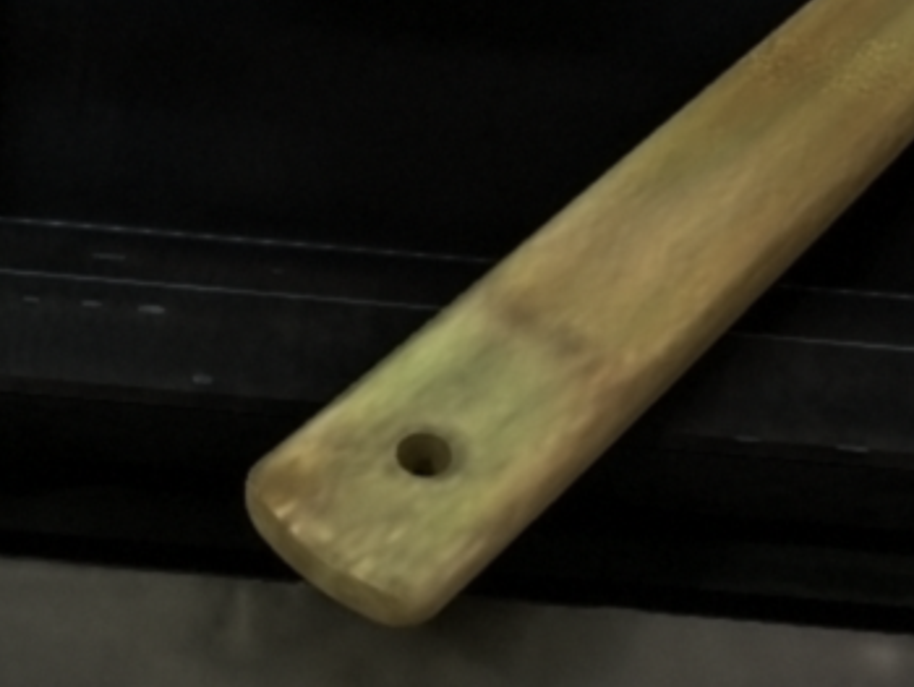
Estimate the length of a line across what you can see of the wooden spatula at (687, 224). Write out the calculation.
Actual span ≈ 2.4 cm
Endpoints: (624, 159), (757, 297)
Span in the image = sqrt((757 - 624)^2 + (297 - 159)^2) = 192 px
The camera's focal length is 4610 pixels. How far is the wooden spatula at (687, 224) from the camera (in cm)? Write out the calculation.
Distance from the camera = focal length * actual span / span in the image = 4610 * 2.4 / 192 = 57.6 cm
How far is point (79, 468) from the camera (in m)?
0.553
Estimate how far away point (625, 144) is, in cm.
56.5
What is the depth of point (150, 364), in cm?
53.2
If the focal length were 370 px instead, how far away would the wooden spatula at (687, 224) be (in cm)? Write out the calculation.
Distance from the camera = focal length * actual span / span in the image = 370 * 2.4 / 192 = 4.6 cm
